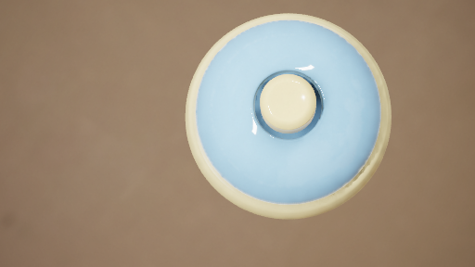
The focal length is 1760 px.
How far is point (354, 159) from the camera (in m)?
0.556
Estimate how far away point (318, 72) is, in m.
0.550
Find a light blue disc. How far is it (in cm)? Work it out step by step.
Position in the image: (300, 155)
Edge pixels: (288, 12), (288, 219)
Size in pixels = 219 - 12 = 207 px
Actual size ≈ 6.7 cm
Depth = focal length * actual size / size in pixels = 1760 * 6.7 / 207 = 57.0 cm
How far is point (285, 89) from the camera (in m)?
0.540
